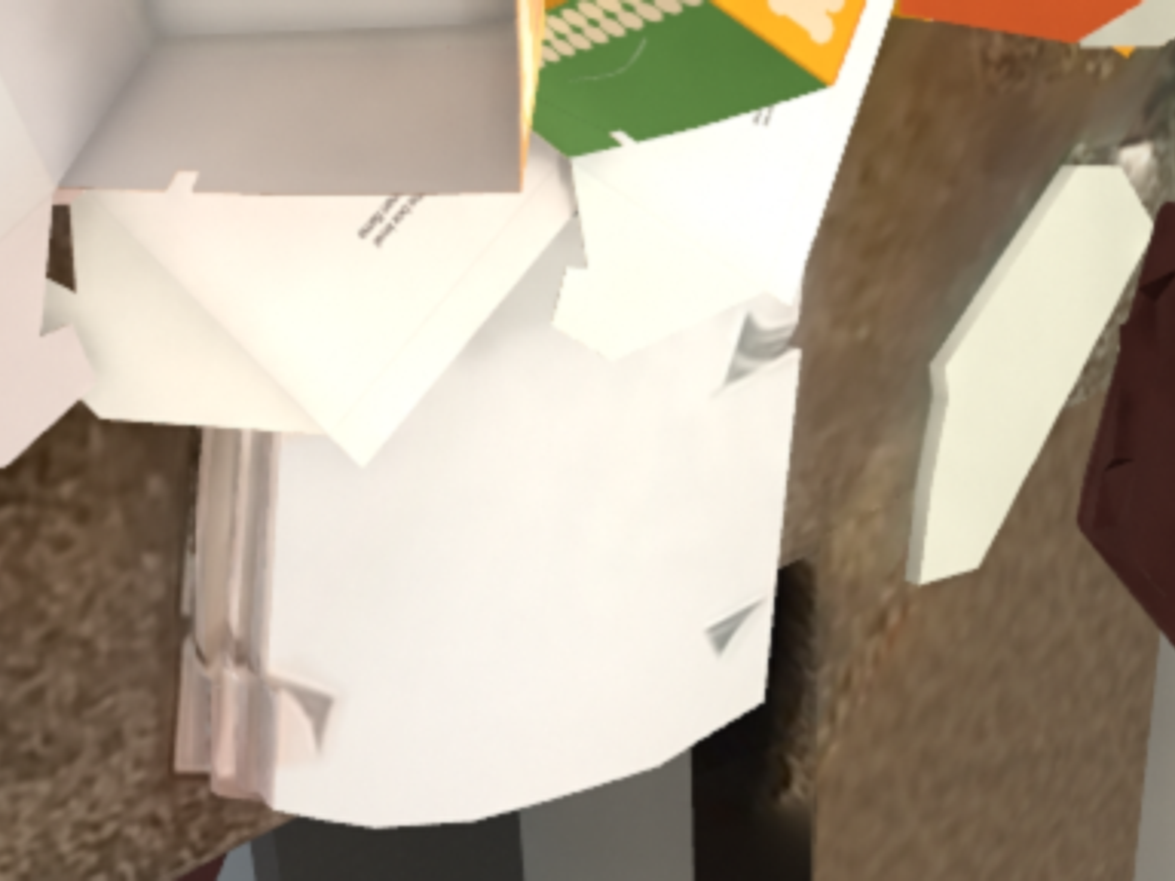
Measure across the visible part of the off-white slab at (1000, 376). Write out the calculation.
Actual span ≈ 27.0 cm
Opposite edges: (909, 553), (1111, 165)
Apparent span = √((1111 − 909)² + (553 − 165)²) = 437 px
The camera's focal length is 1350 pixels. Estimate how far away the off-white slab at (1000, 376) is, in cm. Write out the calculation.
Distance = focal length × actual span ÷ apparent span = 1350 × 27.0 ÷ 437 = 83.4 cm
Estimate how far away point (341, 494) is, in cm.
47.2
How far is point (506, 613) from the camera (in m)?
0.535
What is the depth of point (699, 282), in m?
0.474
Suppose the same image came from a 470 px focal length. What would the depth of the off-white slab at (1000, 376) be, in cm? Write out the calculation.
Distance = focal length × actual span ÷ apparent span = 470 × 27.0 ÷ 437 = 29.0 cm
